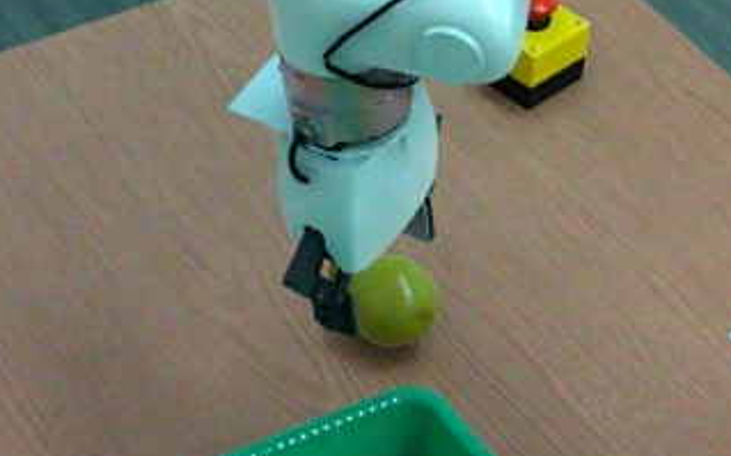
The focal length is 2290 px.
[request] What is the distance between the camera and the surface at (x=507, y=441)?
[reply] Relative to the camera, the surface at (x=507, y=441) sits at a depth of 1.61 m.
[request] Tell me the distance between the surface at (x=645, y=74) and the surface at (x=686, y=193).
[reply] Measured in 3D, the distance from the surface at (x=645, y=74) to the surface at (x=686, y=193) is 0.15 m.
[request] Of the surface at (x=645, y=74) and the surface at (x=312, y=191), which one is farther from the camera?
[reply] Checking the surface at (x=312, y=191) against the surface at (x=645, y=74), the farther from the camera turns out to be the surface at (x=645, y=74).
